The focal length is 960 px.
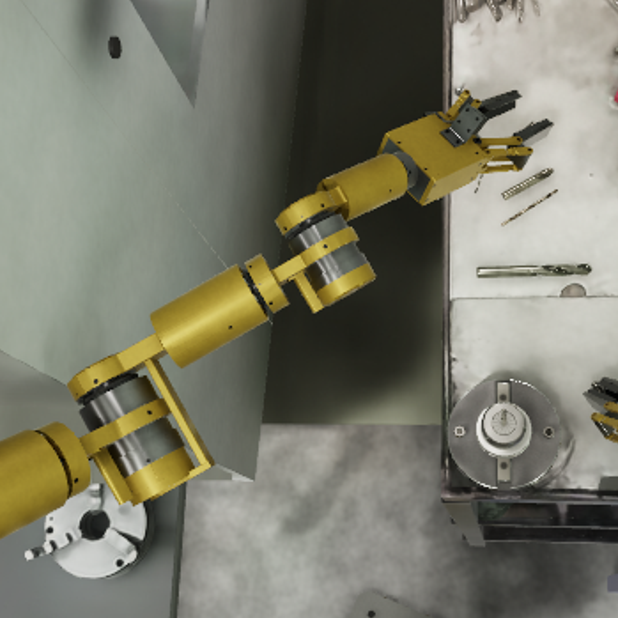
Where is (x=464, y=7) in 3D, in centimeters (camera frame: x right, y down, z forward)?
(21.2, -40.9, 132.2)

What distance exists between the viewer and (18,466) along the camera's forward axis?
2.821 feet

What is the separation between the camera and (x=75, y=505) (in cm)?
224.8

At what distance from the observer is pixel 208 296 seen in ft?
3.157

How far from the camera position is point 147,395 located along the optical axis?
97.1 centimetres

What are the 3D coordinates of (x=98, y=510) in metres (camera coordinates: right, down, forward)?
(-0.501, 0.481, 2.281)

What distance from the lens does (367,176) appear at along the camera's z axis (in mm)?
1014

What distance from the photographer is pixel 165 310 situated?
38.24 inches

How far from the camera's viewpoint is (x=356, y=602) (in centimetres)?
213.6

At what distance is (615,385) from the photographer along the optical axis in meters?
1.069

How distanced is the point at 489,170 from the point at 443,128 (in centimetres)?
7.8

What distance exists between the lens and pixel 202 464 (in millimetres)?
965

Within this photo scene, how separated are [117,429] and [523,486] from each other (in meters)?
0.467

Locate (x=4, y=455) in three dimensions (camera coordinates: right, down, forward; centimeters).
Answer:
(-27.3, 13.2, 86.3)
